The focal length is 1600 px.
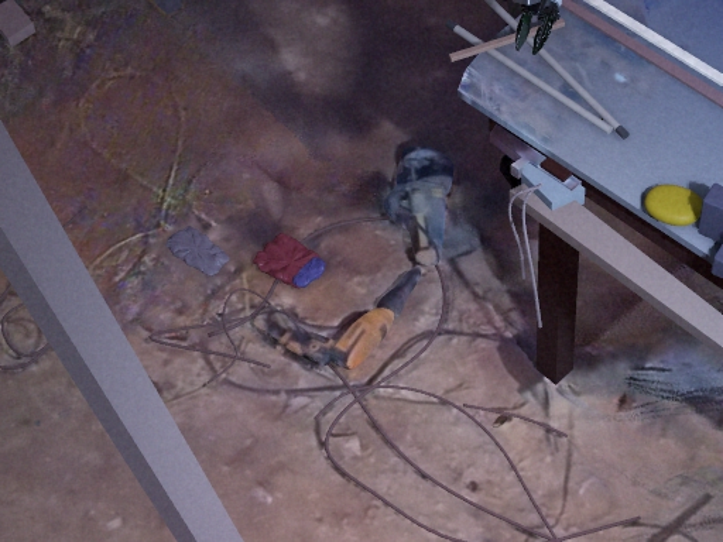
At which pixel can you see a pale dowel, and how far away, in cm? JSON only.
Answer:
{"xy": [623, 134], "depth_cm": 307.1}

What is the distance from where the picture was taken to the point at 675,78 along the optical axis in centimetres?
315.8

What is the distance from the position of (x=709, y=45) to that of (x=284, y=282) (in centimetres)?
118.6

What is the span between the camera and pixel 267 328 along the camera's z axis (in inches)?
147.06

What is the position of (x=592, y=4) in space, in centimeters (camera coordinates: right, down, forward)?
(47.4, -54.7, 328.7)

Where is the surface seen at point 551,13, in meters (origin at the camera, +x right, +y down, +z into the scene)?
(0.356, -0.483, 3.000)

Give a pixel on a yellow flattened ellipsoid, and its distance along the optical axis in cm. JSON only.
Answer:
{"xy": [670, 206], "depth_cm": 294.0}

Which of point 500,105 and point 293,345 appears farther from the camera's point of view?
point 293,345

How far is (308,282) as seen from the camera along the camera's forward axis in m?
3.826

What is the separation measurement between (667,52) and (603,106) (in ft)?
0.627

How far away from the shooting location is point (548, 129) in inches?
122.51

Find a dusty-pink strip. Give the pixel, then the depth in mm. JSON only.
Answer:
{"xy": [679, 74], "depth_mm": 3155}

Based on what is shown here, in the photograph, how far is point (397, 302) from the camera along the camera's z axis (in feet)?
12.340

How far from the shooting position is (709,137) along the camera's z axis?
306.8cm

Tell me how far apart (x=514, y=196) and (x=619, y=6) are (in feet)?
1.684

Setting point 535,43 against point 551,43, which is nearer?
point 535,43

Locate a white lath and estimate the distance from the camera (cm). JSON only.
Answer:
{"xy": [709, 72], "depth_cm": 314.7}

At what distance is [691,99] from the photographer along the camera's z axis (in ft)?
10.258

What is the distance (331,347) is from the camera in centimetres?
370.4

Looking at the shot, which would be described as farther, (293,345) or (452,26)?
(293,345)

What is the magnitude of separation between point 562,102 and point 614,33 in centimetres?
21.4
